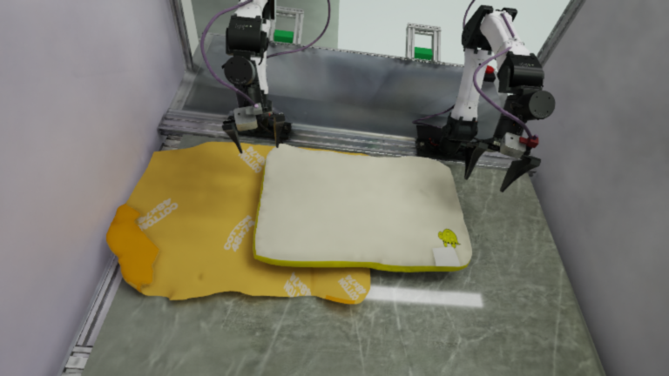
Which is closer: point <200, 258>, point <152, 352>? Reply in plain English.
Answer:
Point <152, 352> is nearer.
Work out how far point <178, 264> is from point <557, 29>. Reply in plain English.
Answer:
1290 millimetres or so.
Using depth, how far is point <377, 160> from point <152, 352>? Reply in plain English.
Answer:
~714 millimetres
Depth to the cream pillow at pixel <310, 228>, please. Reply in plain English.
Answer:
About 890 millimetres from the camera.
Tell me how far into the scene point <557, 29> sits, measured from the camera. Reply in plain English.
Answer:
Point <557, 29> sits about 1173 millimetres away.
